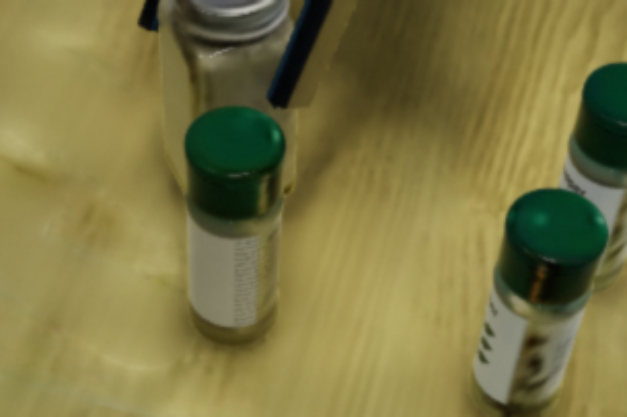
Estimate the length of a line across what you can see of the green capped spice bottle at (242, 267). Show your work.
Real size: about 3.3 cm
Endpoints: (189, 266), (279, 269)
Apparent size = sqrt((279 - 189)^2 + (269 - 266)^2) = 90 px
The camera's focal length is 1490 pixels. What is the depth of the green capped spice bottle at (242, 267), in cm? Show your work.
Depth = focal length * real size / apparent size = 1490 * 3.3 / 90 = 54.6 cm
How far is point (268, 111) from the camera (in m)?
0.561
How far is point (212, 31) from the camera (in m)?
0.525
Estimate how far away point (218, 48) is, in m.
0.531
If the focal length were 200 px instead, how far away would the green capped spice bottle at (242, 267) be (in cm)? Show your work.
Depth = focal length * real size / apparent size = 200 * 3.3 / 90 = 7.3 cm
